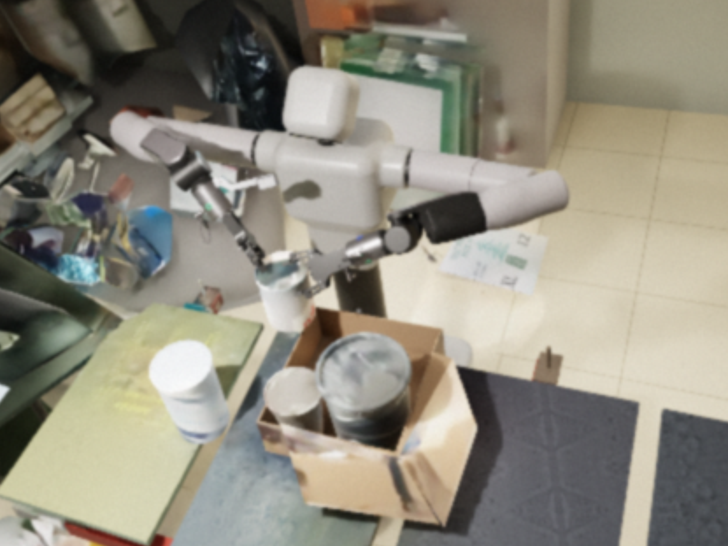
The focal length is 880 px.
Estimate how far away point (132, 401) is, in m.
2.081
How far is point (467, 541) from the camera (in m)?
1.697
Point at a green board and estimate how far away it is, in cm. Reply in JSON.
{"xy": [104, 467], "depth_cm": 195.3}
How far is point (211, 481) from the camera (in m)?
1.884
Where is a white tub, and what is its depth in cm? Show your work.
Pixel: (181, 387)
Edge pixels: (173, 344), (206, 442)
Span in the image = √((206 − 173)² + (442 − 344)²) = 103 px
Actual span ≈ 23.4 cm
Depth = focal length × actual span / span in the image = 880 × 23.4 / 103 = 199.9 cm
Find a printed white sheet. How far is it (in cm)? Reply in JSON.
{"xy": [509, 246], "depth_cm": 346.0}
